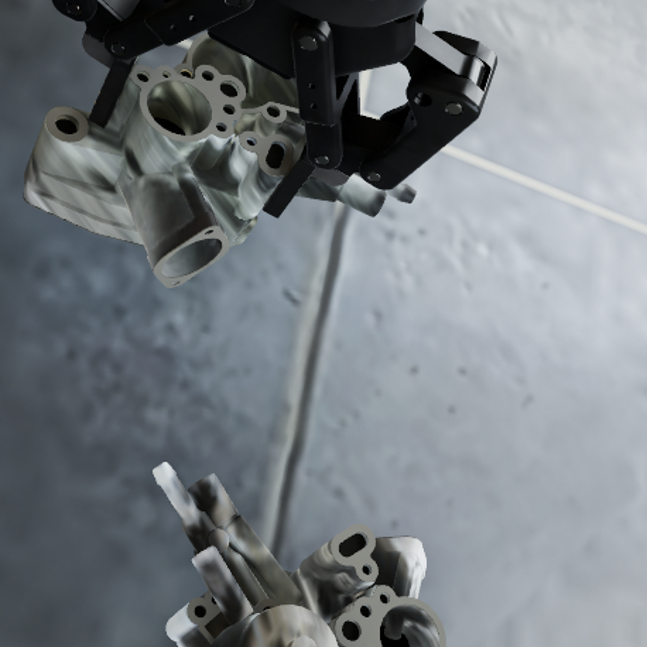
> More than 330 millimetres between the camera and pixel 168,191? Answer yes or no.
Yes.
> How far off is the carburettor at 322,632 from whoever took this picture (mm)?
About 418 millimetres.
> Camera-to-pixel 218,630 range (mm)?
About 469 millimetres.
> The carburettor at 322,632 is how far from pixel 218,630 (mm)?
About 65 millimetres.
